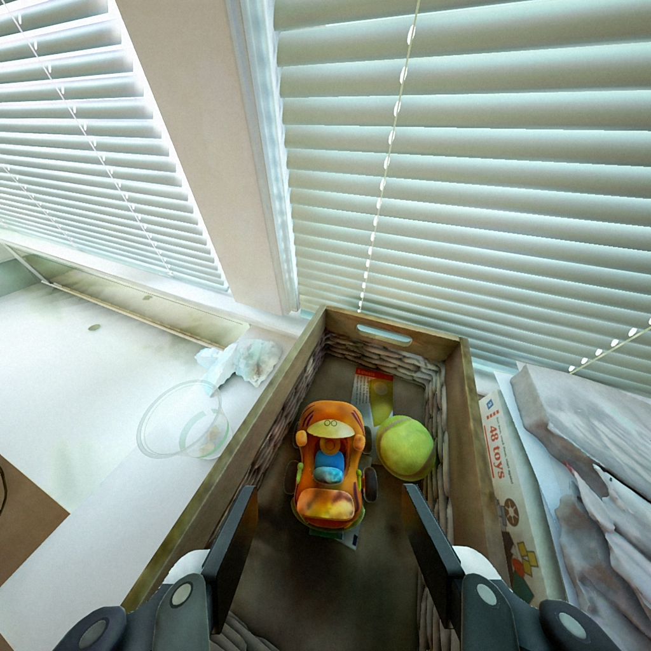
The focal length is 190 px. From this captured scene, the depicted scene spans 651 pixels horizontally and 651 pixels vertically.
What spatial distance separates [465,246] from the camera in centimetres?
23.0

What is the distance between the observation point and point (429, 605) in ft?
0.484

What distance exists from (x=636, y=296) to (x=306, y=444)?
0.380 metres

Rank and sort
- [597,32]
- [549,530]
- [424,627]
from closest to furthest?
[597,32], [424,627], [549,530]

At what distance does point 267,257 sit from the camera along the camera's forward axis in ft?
1.067

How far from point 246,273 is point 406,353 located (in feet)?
1.042

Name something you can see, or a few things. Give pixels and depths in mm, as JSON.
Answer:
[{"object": "crumpled tissue", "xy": [242, 358], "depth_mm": 377}, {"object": "tennis ball", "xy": [398, 450], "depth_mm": 194}, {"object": "clear container", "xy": [183, 429], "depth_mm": 282}]

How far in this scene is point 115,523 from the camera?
244mm

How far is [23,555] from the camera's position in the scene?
0.908 meters

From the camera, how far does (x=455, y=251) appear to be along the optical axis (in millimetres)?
234

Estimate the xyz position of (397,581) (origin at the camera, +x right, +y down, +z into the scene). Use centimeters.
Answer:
(6.5, 23.2, 17.3)

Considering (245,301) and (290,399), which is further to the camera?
(245,301)

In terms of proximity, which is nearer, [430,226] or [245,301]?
[430,226]

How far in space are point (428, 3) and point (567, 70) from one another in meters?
0.110

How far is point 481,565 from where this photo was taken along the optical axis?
68 mm

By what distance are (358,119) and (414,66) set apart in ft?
0.174

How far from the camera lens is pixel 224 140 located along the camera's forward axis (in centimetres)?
23.1

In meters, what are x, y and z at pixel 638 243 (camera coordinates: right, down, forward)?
(0.285, -0.075, 0.174)
